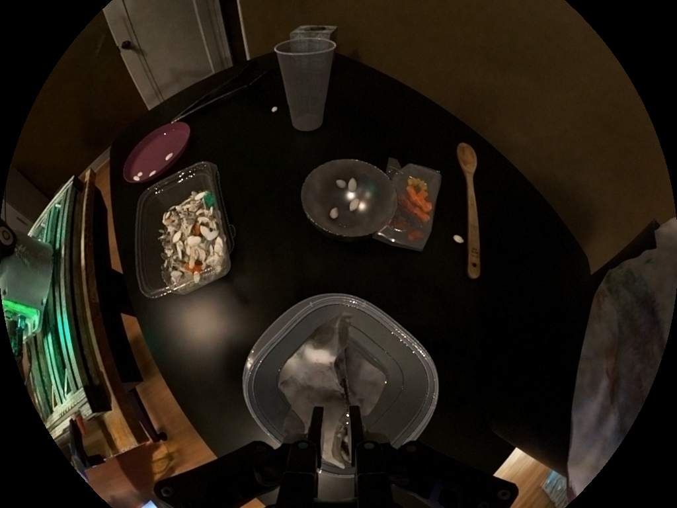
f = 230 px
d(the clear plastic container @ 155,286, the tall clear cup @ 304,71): 368 mm.
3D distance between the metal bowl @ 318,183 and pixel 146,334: 344 mm.
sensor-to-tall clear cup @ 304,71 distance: 278 mm.
